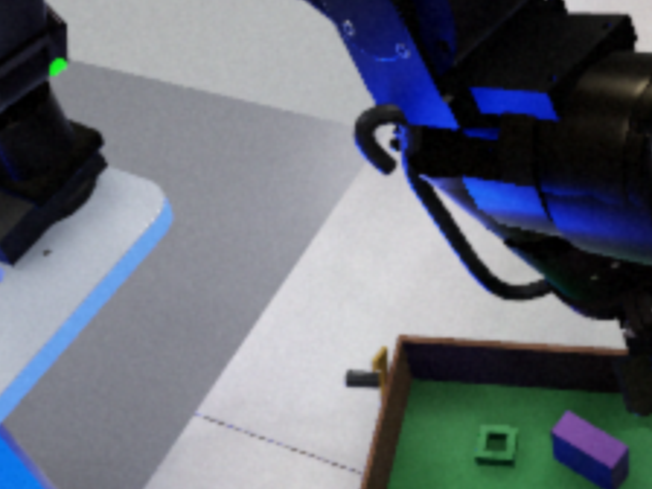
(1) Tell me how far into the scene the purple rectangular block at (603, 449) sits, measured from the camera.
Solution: 54.0 cm
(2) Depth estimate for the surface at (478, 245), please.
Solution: 68.8 cm
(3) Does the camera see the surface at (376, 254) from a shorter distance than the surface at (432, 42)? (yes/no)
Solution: No
